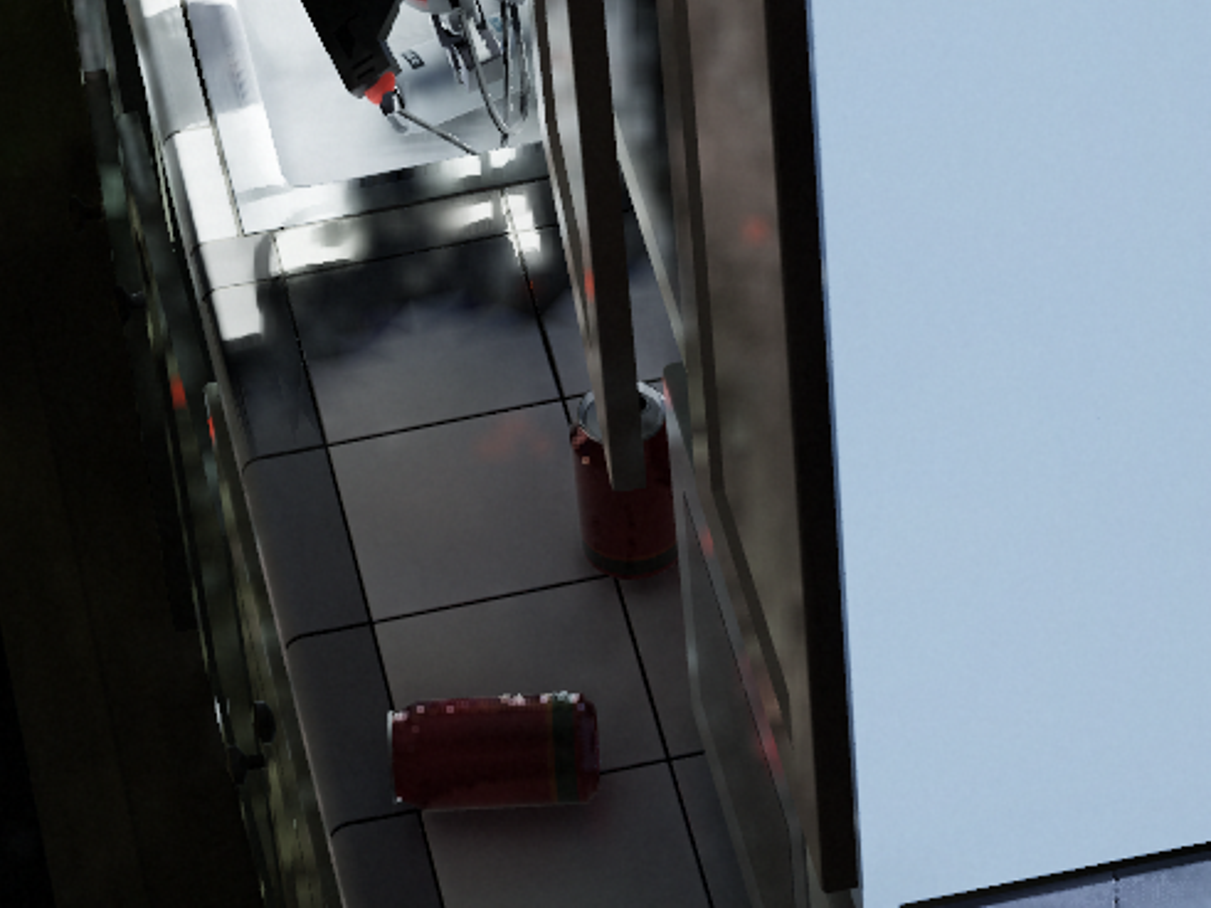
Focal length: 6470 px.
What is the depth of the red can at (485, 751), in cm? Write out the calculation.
Real size ≈ 12.4 cm
Edge pixels: (387, 757), (598, 746)
Size in the image = √((598 - 387)² + (757 - 746)²) = 211 px
Depth = focal length · real size / size in the image = 6470 · 12.4 / 211 = 380.2 cm
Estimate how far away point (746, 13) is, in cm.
290.4
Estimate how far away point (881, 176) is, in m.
2.917
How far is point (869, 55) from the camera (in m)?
2.864
